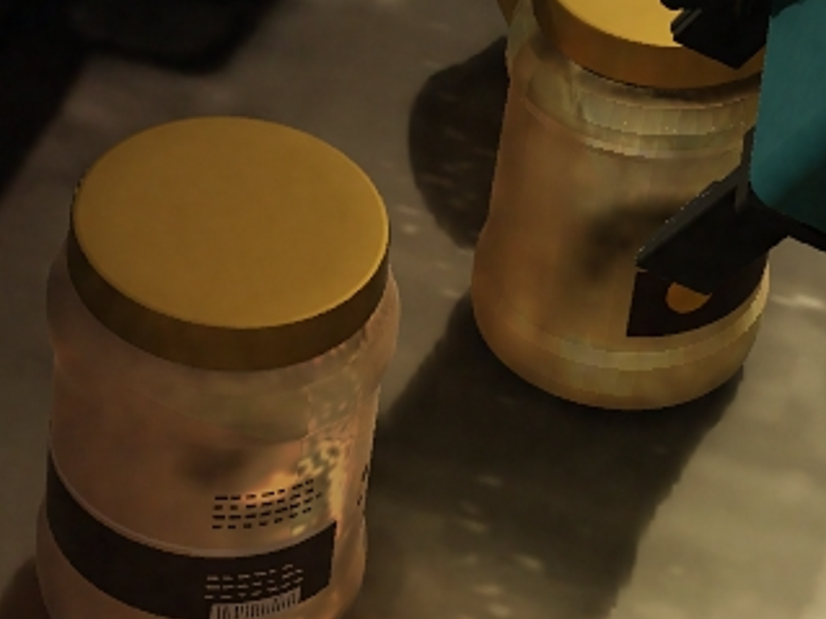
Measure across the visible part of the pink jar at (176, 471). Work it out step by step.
True span ≈ 9.5 cm
Opposite edges: (47, 460), (367, 488)
Span in pixels = √((367 - 47)² + (488 - 460)²) = 321 px
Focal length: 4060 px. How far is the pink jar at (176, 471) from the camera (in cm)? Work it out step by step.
Depth = focal length · true span / span in pixels = 4060 · 9.5 / 321 = 120.2 cm
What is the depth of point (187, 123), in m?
1.179
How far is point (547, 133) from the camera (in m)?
1.261
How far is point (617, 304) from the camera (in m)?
1.291
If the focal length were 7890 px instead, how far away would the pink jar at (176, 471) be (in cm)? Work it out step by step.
Depth = focal length · true span / span in pixels = 7890 · 9.5 / 321 = 233.5 cm
